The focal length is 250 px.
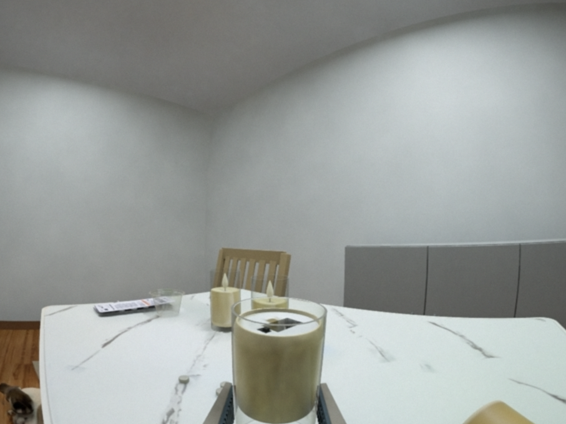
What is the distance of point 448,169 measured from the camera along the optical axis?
49.14 inches

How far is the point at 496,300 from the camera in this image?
0.692 meters

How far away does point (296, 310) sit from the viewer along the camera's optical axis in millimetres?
150

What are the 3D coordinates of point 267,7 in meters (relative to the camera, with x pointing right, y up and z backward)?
(-0.101, 1.413, -1.356)

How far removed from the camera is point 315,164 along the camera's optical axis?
189.4 centimetres

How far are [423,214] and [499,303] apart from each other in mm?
737

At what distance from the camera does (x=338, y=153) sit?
1765mm

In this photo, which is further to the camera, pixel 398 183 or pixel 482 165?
pixel 398 183

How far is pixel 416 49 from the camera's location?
1.365 metres

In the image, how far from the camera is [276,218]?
2.113 metres

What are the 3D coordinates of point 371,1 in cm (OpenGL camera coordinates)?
(59.9, 142.3, -123.2)

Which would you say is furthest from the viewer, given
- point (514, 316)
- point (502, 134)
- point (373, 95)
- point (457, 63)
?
point (373, 95)

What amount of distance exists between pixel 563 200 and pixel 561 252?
0.554 metres

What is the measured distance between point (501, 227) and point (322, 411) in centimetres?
146.9

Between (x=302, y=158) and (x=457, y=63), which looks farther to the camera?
(x=302, y=158)

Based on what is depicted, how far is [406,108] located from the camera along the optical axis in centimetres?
143.2

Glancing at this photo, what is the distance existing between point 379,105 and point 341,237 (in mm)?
960
